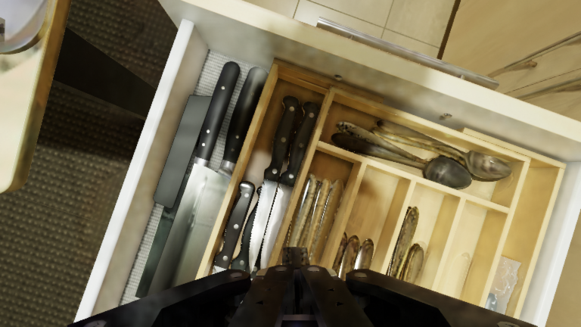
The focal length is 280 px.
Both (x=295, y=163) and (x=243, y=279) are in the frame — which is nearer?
(x=243, y=279)

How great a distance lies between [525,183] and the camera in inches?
14.05

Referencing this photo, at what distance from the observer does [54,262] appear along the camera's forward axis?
3.320ft

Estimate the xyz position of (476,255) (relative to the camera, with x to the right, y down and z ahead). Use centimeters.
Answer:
(22.6, 11.2, 34.0)

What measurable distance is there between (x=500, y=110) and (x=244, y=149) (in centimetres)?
25.1

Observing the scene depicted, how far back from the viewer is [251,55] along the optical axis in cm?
32.3

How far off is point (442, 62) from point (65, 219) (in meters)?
1.259

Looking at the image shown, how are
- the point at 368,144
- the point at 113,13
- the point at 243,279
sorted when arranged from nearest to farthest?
the point at 243,279 → the point at 368,144 → the point at 113,13

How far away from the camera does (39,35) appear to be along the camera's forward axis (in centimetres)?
31.1

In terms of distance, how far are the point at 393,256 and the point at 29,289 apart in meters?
1.307

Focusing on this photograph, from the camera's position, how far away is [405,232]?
1.088 feet

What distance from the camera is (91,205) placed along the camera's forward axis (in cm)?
102.4

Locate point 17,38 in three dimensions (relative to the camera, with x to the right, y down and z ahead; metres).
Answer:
(-0.299, -0.137, 0.306)

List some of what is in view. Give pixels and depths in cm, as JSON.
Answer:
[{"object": "steak knife", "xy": [239, 219], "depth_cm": 33.1}, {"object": "utensil", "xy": [448, 178], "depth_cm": 33.8}, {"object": "metal spoon", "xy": [476, 165], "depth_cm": 34.4}, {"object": "blade guard", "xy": [180, 140], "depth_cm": 33.1}, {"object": "knives", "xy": [323, 231], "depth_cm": 33.0}]

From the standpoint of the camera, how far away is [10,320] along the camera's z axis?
99.9 cm

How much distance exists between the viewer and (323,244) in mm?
332

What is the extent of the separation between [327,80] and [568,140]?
241mm
